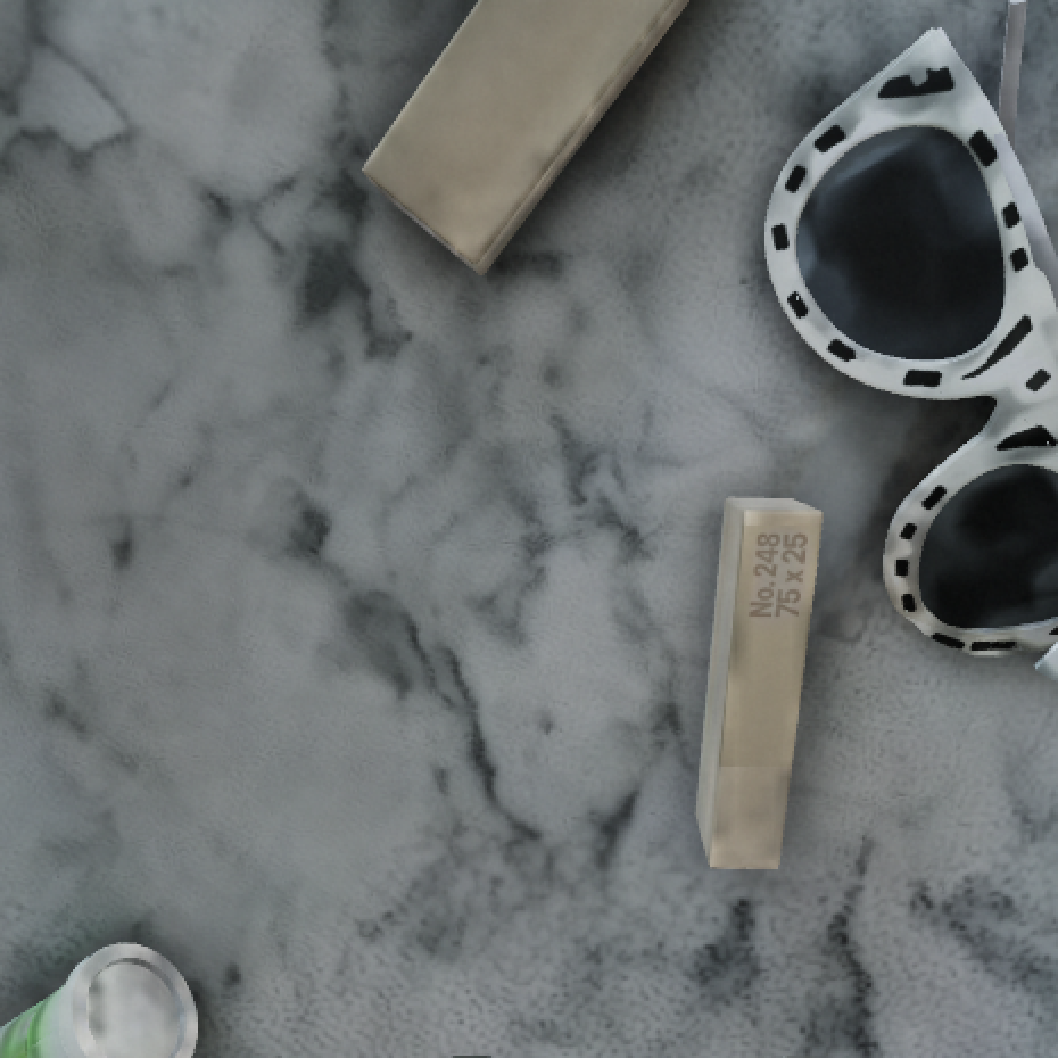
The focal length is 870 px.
What is the true length of the wooden block near [738, 811], not its size in pixels? Tell me briefly.
Answer:
About 8 centimetres, I think.
